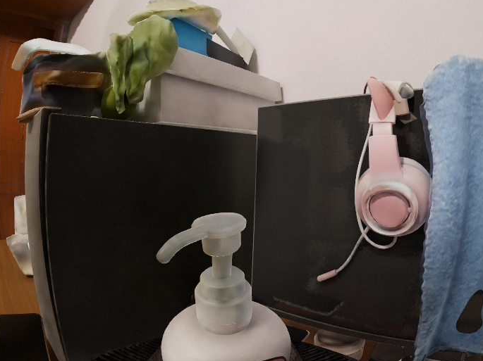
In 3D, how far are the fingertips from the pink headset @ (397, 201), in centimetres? 21.1 cm
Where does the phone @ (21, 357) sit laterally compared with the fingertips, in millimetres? left: 266 mm
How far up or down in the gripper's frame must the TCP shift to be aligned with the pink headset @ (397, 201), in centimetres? up: 7.4 cm
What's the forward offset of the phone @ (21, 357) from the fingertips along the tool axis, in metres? 0.084 m
